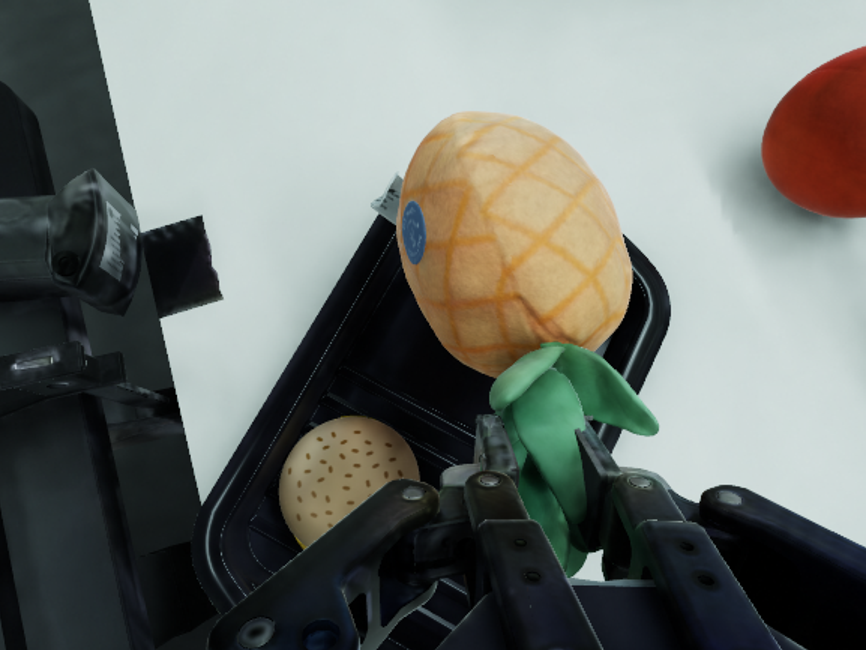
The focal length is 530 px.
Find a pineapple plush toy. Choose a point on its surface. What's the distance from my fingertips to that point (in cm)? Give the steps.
Where the fingertips would meet: pixel (532, 448), depth ~ 17.3 cm
Pineapple plush toy: pixel (532, 302), depth ~ 16.0 cm
Ahead = object depth - fingertip depth = 16.0 - 17.3 = -1.3 cm
Right of the fingertips ~ -0.2 cm
Down from the fingertips ~ -4.5 cm
Straight-line distance = sqrt(ahead**2 + right**2 + down**2) = sqrt((-1.3)**2 + (-0.2)**2 + (-4.5)**2) = 4.7 cm
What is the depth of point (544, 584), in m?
0.087
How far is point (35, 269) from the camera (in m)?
0.243
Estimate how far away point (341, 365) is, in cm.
27.6
